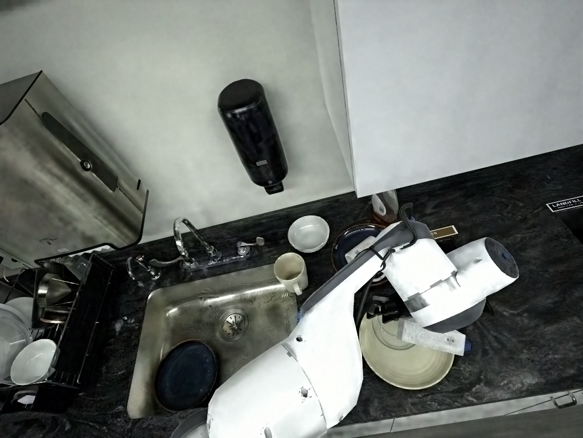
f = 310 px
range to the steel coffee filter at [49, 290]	0.92 metres
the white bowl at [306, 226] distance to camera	1.08 metres
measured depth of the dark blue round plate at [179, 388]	0.99 metres
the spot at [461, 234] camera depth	0.95 metres
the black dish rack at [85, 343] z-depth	0.93 metres
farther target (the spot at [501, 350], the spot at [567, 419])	The spot at [567, 419]
